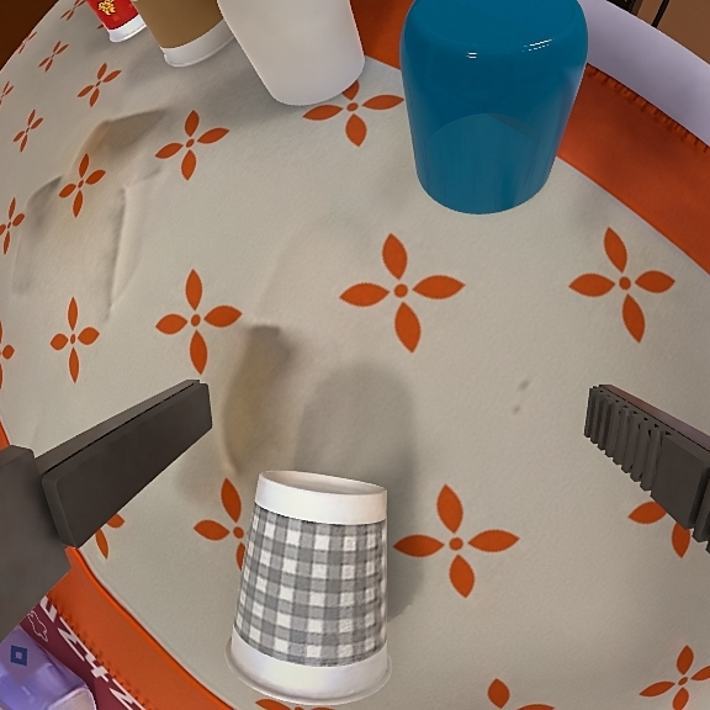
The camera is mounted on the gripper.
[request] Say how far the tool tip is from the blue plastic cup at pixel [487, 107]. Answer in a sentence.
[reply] Distance is 0.098 m.
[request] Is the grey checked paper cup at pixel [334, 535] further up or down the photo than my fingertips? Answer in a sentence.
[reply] The grey checked paper cup at pixel [334, 535] is further down in the photo.
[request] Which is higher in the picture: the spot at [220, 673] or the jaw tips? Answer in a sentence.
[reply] The jaw tips are higher in the picture.
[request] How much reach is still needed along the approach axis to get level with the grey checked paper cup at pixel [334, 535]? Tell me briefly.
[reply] 0.034 m in the pointing direction.
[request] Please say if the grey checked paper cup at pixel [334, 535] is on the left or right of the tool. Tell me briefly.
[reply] From what I can see, left.
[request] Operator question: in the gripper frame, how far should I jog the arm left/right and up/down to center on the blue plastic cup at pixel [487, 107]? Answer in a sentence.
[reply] Go 0.028 m right and 0.086 m up.
